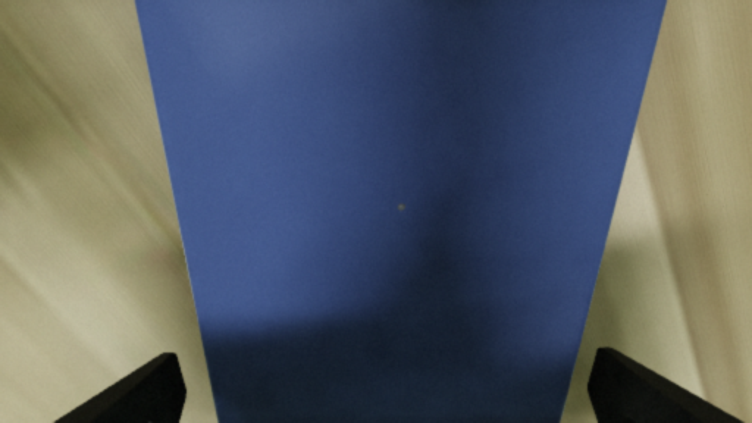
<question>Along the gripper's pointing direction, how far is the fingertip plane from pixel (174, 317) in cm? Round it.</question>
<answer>3 centimetres</answer>
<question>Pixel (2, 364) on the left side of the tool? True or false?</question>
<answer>True</answer>
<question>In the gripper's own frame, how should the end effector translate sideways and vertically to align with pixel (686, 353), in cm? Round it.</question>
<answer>Right by 10 centimetres, then down by 2 centimetres</answer>
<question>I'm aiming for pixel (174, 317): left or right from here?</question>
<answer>Left</answer>
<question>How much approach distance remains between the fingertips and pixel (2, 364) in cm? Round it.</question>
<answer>3 centimetres</answer>
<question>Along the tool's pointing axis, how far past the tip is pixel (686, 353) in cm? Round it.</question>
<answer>3 centimetres</answer>
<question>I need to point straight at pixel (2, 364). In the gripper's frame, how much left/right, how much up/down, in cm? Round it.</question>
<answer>Left by 12 centimetres, then down by 3 centimetres</answer>
